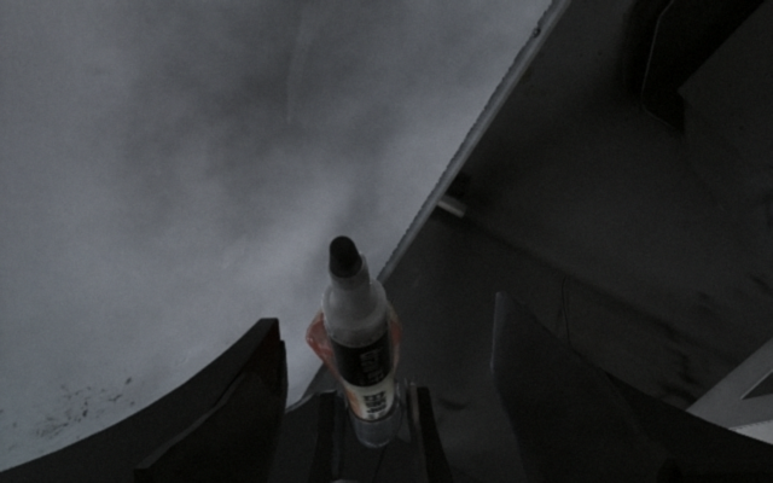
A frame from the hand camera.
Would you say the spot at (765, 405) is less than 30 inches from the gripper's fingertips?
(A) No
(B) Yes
(B)

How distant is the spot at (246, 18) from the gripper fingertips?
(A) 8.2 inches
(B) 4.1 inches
(B)

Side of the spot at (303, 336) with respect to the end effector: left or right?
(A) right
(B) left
(B)

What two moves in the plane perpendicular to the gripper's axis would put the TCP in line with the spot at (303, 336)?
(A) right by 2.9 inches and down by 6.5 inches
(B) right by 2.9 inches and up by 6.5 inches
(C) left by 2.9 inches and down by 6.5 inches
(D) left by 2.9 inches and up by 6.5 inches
(C)

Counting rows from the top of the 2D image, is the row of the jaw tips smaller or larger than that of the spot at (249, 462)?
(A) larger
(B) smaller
(B)

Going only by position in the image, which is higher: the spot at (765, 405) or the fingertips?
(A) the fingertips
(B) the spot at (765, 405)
(A)

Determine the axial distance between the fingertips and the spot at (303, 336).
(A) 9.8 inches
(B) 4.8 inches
(A)

